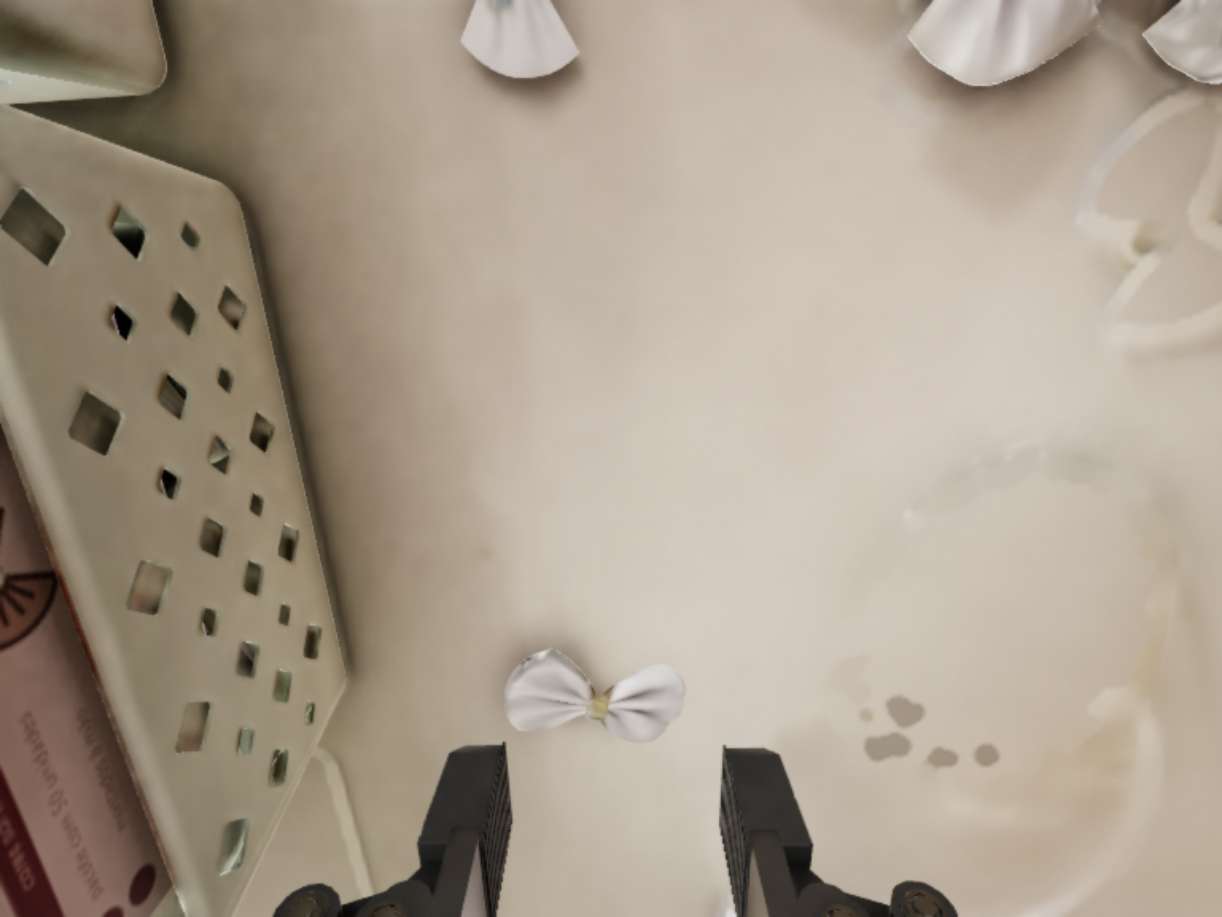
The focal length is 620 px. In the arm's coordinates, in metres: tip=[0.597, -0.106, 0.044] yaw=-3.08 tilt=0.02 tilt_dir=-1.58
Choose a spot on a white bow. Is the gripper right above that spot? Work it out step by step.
White bow: at (541, 43)
Going straight down, the gripper lands at: (613, 613)
Offset right in the image ≈ -0.013 m
Offset up in the image ≈ 0.118 m
Image right, in the arm's axes = (cos(yaw), sin(yaw)) = (cos(-3.08), sin(-3.08)) = (-0.998, -0.062)
Image up, in the arm's axes = (-sin(yaw), cos(yaw)) = (0.062, -0.998)
Move = offset right · image right + offset up · image up = -0.013 · (-0.998, -0.062) + 0.118 · (0.062, -0.998) = (0.020, -0.117) m
Goal = tip + move = (0.597, -0.106) + (0.020, -0.117) = (0.617, -0.223) m
Distance to move = √(0.020² + (-0.117)²) = 0.119 m
Lined up (within 0.02 m)? 0.119 ≥ 0.02, so no
